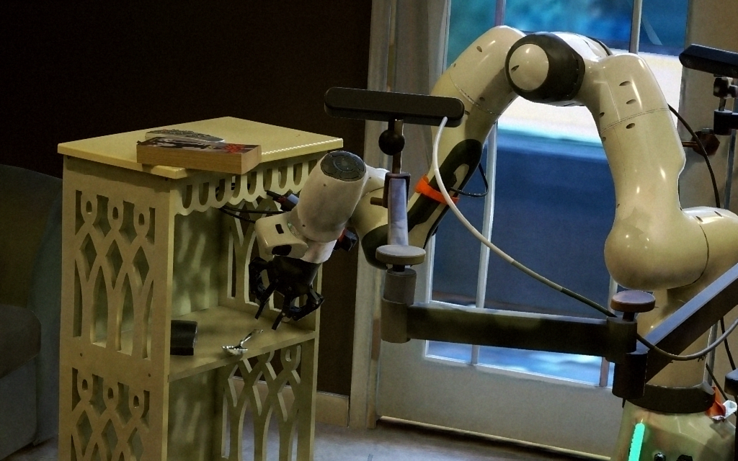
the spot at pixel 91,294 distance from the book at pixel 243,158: 0.4 metres
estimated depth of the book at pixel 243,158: 3.1 metres
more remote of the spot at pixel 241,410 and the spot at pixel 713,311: the spot at pixel 241,410
